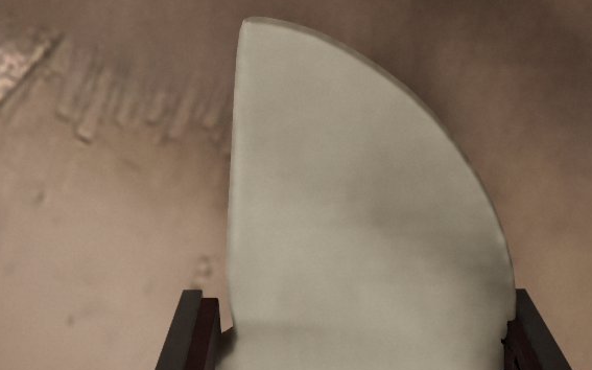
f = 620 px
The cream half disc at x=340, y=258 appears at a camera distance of 102 mm.
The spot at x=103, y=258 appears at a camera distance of 157 mm.
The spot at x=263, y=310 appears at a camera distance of 104 mm.
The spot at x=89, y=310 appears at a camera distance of 161 mm.
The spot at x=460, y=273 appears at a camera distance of 102 mm.
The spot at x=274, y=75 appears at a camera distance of 96 mm.
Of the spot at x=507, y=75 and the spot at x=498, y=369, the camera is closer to the spot at x=498, y=369.
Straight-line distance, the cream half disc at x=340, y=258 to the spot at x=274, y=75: 31 mm.
